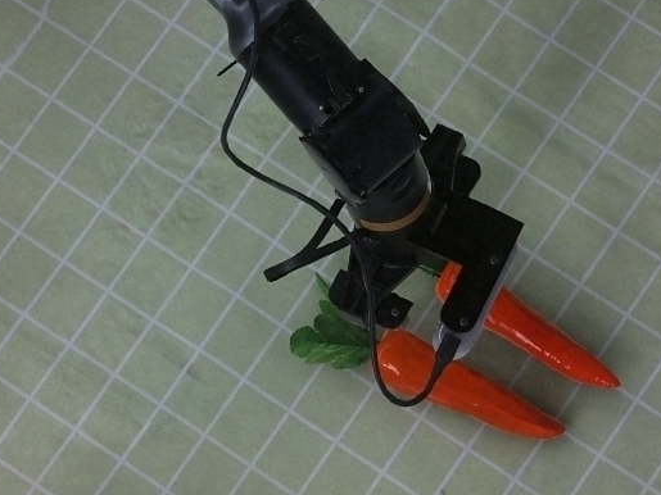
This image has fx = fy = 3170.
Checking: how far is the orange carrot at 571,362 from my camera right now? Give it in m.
2.20
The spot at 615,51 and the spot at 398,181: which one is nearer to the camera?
spot at 398,181
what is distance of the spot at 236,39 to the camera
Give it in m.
1.94
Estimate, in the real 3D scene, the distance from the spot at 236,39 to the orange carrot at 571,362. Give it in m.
0.40
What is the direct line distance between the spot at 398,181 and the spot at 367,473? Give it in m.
0.31
